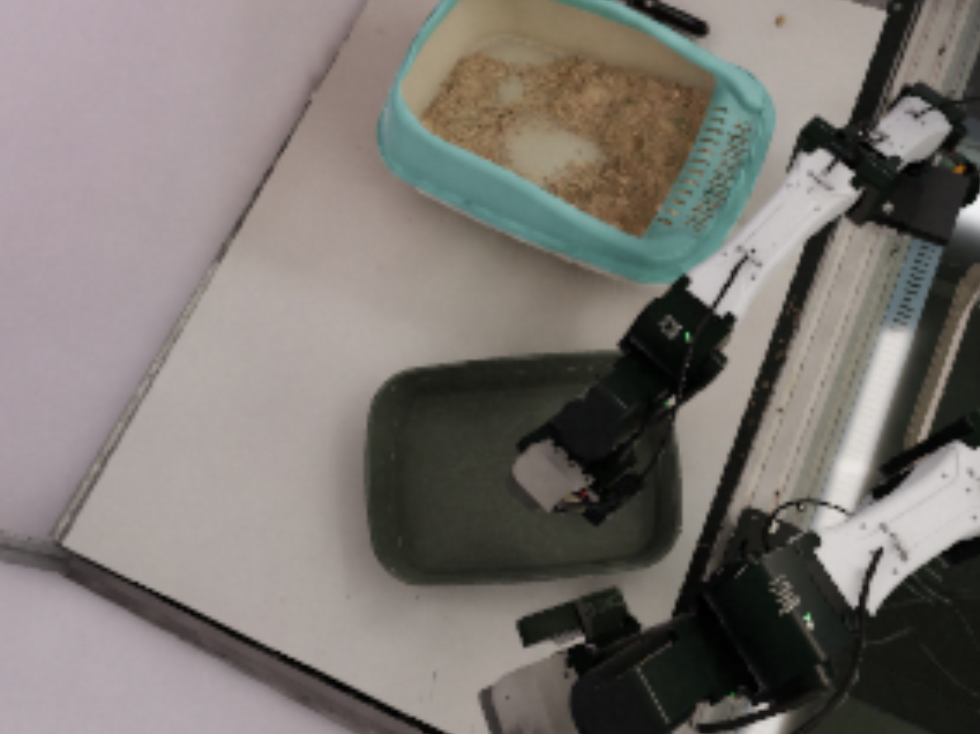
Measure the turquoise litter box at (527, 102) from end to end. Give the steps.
Real span ~ 48.5 cm
Edge pixels: (412, 44), (743, 210)
Span in the image = sqrt((743 - 412)**2 + (210 - 44)**2) = 370 px
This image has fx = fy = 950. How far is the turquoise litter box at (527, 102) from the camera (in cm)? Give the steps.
Depth = focal length * real span / span in the image = 950 * 48.5 / 370 = 124.5 cm
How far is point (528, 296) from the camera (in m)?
1.227
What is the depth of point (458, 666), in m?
1.076
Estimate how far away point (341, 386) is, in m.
1.203
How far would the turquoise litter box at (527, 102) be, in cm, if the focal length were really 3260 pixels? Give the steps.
Depth = focal length * real span / span in the image = 3260 * 48.5 / 370 = 427.3 cm
